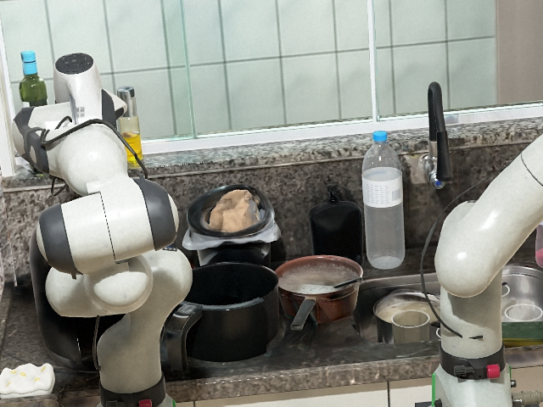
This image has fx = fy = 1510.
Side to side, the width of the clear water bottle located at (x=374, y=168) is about 0.09 m.
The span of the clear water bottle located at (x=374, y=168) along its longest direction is 0.30 m.
